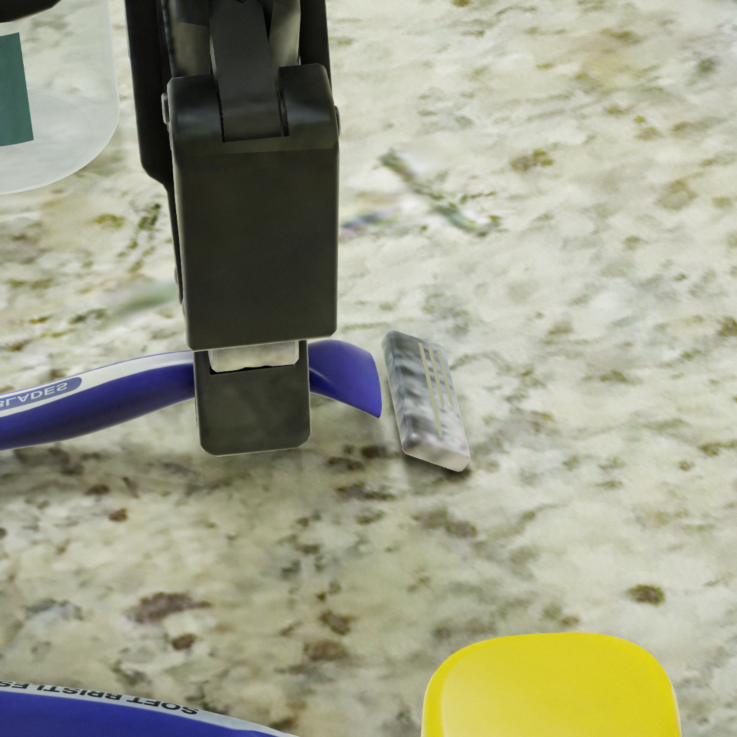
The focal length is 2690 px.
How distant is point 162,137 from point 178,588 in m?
0.093

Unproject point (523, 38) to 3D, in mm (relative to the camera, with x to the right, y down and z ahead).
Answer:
(39, -83, 676)

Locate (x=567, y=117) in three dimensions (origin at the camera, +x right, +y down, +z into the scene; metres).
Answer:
(0.048, -0.060, 0.646)

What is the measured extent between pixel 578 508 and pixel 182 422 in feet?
0.283

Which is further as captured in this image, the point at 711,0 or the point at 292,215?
the point at 711,0

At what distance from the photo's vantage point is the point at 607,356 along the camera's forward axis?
57.1 cm

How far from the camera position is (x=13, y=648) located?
0.508m

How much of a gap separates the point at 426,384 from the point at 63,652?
97 millimetres

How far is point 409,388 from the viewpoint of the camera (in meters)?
0.548

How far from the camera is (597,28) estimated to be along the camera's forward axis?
2.225 feet

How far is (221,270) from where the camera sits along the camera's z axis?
17.95 inches

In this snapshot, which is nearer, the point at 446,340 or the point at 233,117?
the point at 233,117

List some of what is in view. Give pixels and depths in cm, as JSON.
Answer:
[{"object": "dark blue razor", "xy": [35, 409], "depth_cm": 53.9}]

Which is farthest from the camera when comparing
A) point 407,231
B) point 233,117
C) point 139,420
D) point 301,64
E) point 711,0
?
point 711,0

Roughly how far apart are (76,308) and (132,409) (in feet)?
0.201

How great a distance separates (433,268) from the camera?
0.599 m

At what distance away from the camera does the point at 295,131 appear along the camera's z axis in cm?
43.3

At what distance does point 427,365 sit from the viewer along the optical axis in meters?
0.559
